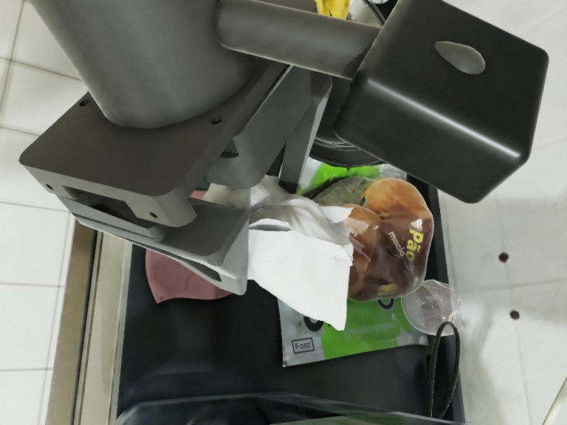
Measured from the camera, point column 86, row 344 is 65 centimetres away.
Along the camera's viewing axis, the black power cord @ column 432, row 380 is 48 centimetres out.
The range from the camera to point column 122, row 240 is 53 centimetres.
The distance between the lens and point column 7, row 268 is 108 centimetres.
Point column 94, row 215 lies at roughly 15 centimetres from the camera.
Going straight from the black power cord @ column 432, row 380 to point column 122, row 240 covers 39 centimetres.
